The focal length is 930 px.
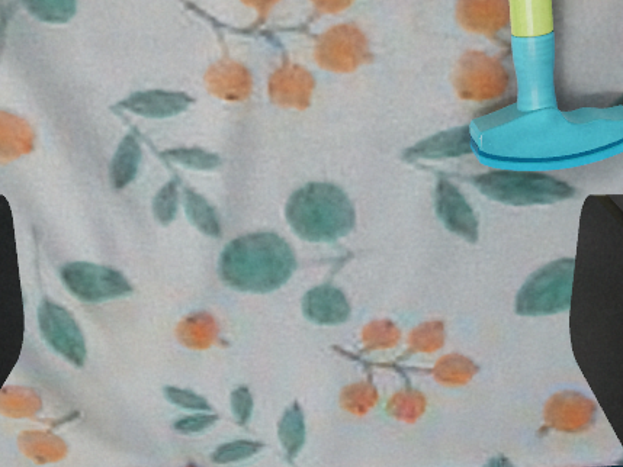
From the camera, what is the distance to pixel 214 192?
42.2 cm

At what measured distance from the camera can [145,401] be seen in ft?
1.529

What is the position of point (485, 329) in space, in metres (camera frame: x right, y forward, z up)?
(0.085, 0.455, -0.047)

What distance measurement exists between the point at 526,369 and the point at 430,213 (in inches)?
3.91

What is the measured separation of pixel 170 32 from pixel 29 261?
128 millimetres

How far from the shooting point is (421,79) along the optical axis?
0.404m

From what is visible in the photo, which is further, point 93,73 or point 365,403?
point 365,403

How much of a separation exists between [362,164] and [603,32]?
0.390 feet

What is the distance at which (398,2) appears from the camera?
39.0 centimetres

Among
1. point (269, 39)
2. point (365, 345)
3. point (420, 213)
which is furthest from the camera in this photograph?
point (365, 345)

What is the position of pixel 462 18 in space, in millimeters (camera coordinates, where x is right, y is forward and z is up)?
(65, 393, 92)

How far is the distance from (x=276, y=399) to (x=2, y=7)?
0.226 metres

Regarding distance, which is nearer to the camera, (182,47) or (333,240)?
(182,47)

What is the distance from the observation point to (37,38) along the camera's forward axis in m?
0.392

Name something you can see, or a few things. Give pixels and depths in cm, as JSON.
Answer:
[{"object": "toy water pump", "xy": [520, 144], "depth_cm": 38.7}]

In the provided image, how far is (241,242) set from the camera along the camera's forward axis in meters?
0.433

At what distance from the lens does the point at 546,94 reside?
383 mm

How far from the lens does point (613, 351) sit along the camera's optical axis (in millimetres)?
102
